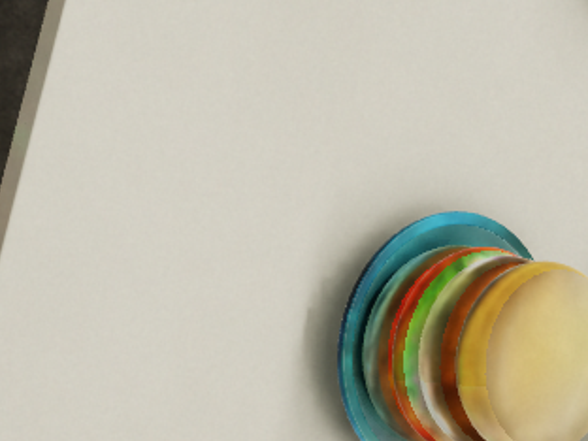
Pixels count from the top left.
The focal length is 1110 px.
Q: The surface at (359, 125) or the surface at (80, 283): which one is nearer the camera?
A: The surface at (80, 283)
Q: Under 93 cm from the camera, the surface at (492, 51)? Return a boolean.
A: True
Q: The surface at (189, 83) and the surface at (492, 51): distance, in centimetres?
A: Approximately 13.1 cm
Q: Using depth, how far is the surface at (80, 283) from the surface at (359, 125), in centimetres?
A: Approximately 12.1 cm
Q: What's the camera's distance to the surface at (189, 83), in centimetres?
A: Approximately 37.6 cm
Q: What's the 3D distance the surface at (138, 179) to the surface at (571, 276), in centimetres?
A: Approximately 14.4 cm
Q: Give me the depth of the surface at (571, 276). (Unit: centimetres)
A: Approximately 37.2 cm
Q: In this picture, how far from the camera is the surface at (575, 311), in centimetres?
A: Approximately 37.0 cm
